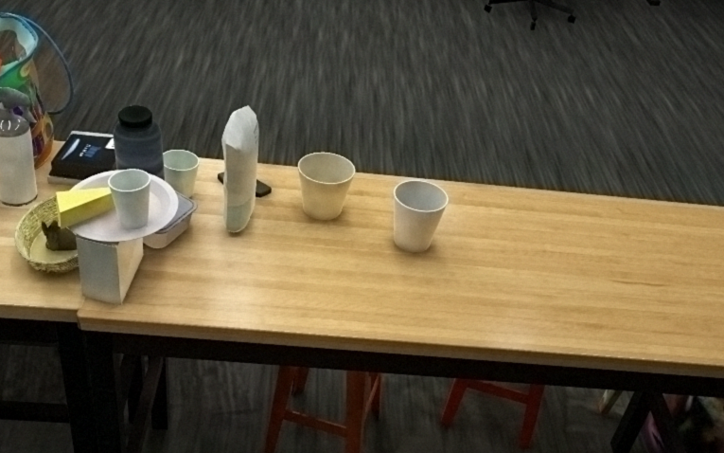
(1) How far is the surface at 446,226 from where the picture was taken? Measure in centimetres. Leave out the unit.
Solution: 193
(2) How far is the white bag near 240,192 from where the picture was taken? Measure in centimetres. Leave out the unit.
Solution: 174
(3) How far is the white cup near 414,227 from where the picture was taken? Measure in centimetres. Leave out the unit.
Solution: 178
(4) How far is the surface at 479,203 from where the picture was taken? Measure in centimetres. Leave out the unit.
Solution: 203
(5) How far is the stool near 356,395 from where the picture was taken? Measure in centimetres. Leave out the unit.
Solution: 228
